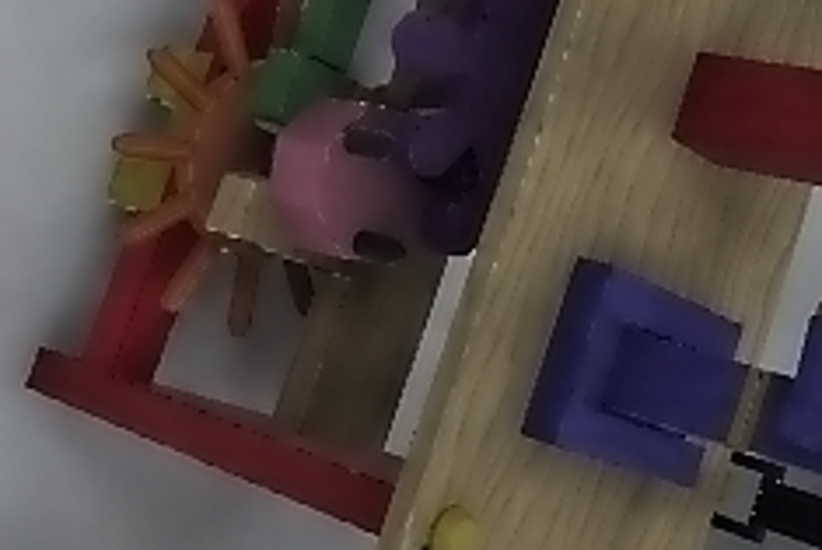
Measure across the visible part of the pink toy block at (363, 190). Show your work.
Real span ≈ 3.0 cm
Edge pixels: (294, 121), (412, 239)
Apparent span = sqrt((412 - 294)^2 + (239 - 121)^2) = 167 px
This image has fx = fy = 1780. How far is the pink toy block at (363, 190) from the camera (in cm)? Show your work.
Depth = focal length * real span / apparent span = 1780 * 3.0 / 167 = 32.0 cm
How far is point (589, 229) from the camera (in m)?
0.290
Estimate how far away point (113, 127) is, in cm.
34.8
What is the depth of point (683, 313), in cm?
30.1
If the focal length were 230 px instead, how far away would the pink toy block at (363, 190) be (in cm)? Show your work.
Depth = focal length * real span / apparent span = 230 * 3.0 / 167 = 4.1 cm
